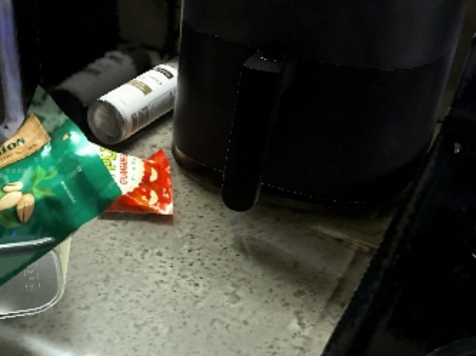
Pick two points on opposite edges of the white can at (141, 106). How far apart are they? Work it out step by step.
Actual span ≈ 5.2 cm
Edge pixels: (128, 82), (150, 122)
Apparent span = √((150 − 128)² + (122 − 82)²) = 46 px
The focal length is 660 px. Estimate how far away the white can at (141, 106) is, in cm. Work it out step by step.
Depth = focal length × actual span ÷ apparent span = 660 × 5.2 ÷ 46 = 74.6 cm
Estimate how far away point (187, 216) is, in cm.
64.8
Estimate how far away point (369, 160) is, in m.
0.612
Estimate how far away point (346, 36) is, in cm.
55.1
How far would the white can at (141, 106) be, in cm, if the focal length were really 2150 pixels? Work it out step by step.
Depth = focal length × actual span ÷ apparent span = 2150 × 5.2 ÷ 46 = 243.0 cm
